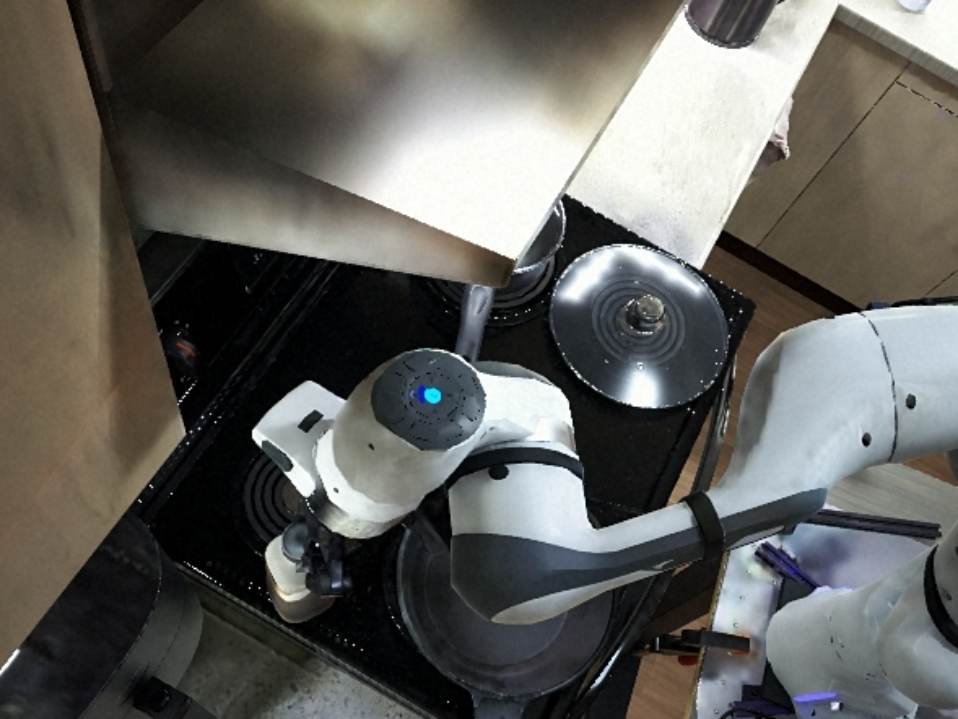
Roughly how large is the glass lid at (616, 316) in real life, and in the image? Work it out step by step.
True size ≈ 26.6 cm
Edges: (554, 285), (722, 368)
Apparent size = √((722 − 554)² + (368 − 285)²) = 187 px
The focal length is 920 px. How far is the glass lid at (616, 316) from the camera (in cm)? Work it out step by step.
Depth = focal length × true size ÷ apparent size = 920 × 26.6 ÷ 187 = 130.9 cm
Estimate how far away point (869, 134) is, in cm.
202.8
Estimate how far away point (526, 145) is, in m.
0.41
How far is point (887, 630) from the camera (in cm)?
92.1
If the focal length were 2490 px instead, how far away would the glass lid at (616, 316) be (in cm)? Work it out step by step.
Depth = focal length × true size ÷ apparent size = 2490 × 26.6 ÷ 187 = 354.2 cm
